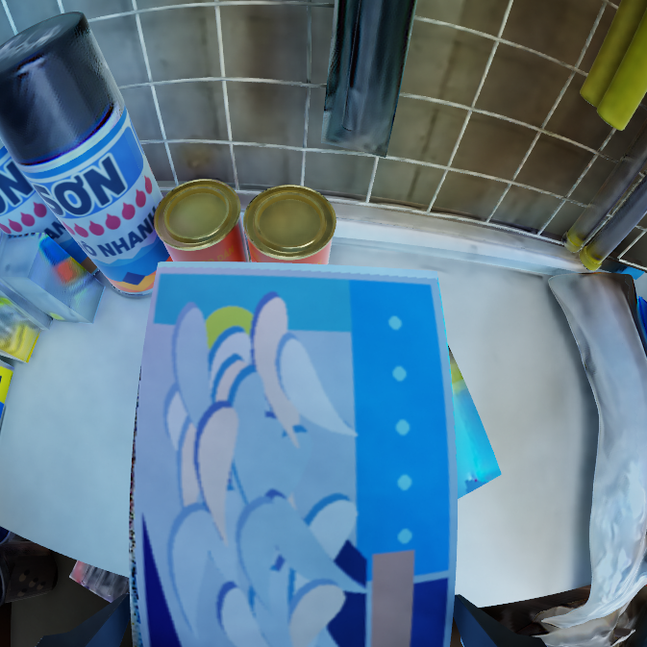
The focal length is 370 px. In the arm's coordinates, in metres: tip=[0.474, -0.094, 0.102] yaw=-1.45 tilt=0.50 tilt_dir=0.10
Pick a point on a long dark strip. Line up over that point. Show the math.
Long dark strip: at (386, 16)
Spot straight below the gripper: (291, 577)
Offset right in the image: about 0.040 m
Offset up in the image: about 0.209 m
Image right, in the arm's axes = (cos(yaw), sin(yaw)) = (cos(-1.45), sin(-1.45)) = (0.121, -0.993)
Image up, in the arm's axes = (-sin(yaw), cos(yaw)) = (0.993, 0.121)
Move = offset right * image right + offset up * image up = 0.040 * (0.121, -0.993) + 0.209 * (0.993, 0.121) = (0.212, -0.014) m
New position = tip + move = (0.474, -0.094) + (0.212, -0.014) = (0.686, -0.108) m
Length of the move = sqrt(0.212^2 + (-0.014)^2) = 0.212 m
Lined up before moving (within 0.02 m)? 0.212 >= 0.02, so no
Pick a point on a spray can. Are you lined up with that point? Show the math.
Spray can: at (119, 214)
Spot straight below the gripper: (291, 577)
Offset right in the image: about -0.099 m
Offset up in the image: about 0.174 m
Image right, in the arm's axes = (cos(yaw), sin(yaw)) = (cos(-1.45), sin(-1.45)) = (0.121, -0.993)
Image up, in the arm's axes = (-sin(yaw), cos(yaw)) = (0.993, 0.121)
Move = offset right * image right + offset up * image up = -0.099 * (0.121, -0.993) + 0.174 * (0.993, 0.121) = (0.161, 0.119) m
New position = tip + move = (0.474, -0.094) + (0.161, 0.119) = (0.635, 0.025) m
Length of the move = sqrt(0.161^2 + 0.119^2) = 0.200 m
Lined up (within 0.02 m)? 0.200 >= 0.02, so no
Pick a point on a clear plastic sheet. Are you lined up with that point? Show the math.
Clear plastic sheet: at (584, 293)
Spot straight below the gripper: (291, 577)
Offset right in the image: about 0.253 m
Offset up in the image: about 0.170 m
Image right, in the arm's axes = (cos(yaw), sin(yaw)) = (cos(-1.45), sin(-1.45)) = (0.121, -0.993)
Image up, in the arm's axes = (-sin(yaw), cos(yaw)) = (0.993, 0.121)
Move = offset right * image right + offset up * image up = 0.253 * (0.121, -0.993) + 0.170 * (0.993, 0.121) = (0.199, -0.231) m
New position = tip + move = (0.474, -0.094) + (0.199, -0.231) = (0.673, -0.325) m
Length of the move = sqrt(0.199^2 + (-0.231)^2) = 0.305 m
Lined up (within 0.02 m)? 0.305 >= 0.02, so no
